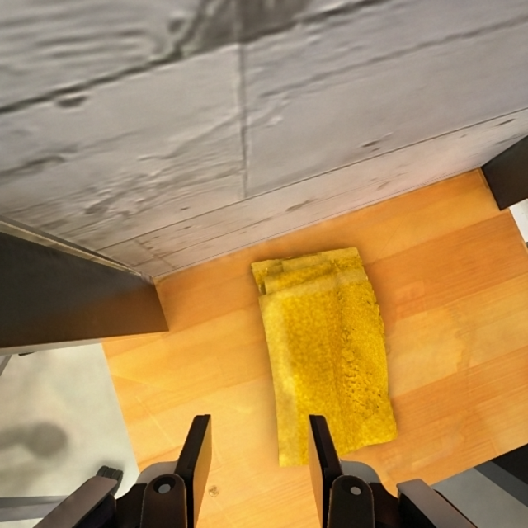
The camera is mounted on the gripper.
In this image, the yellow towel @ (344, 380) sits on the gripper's right.
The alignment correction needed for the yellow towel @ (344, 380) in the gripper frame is 7.0 centimetres to the right and 3.6 centimetres down.
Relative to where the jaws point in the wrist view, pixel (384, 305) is 2.2 centimetres up.
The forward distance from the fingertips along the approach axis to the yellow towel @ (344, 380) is 13.2 centimetres.
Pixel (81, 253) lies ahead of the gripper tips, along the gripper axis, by 3.0 centimetres.
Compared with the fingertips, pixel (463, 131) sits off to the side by 12.5 centimetres to the right.
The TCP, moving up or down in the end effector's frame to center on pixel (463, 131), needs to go 15.1 centimetres up.
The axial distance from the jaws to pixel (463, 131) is 7.4 centimetres.
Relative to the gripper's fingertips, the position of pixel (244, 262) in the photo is higher.
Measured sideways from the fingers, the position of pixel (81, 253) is 9.1 centimetres to the left.
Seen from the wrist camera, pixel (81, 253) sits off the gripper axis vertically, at 7.9 centimetres up.
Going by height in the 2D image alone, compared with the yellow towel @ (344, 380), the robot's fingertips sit lower.
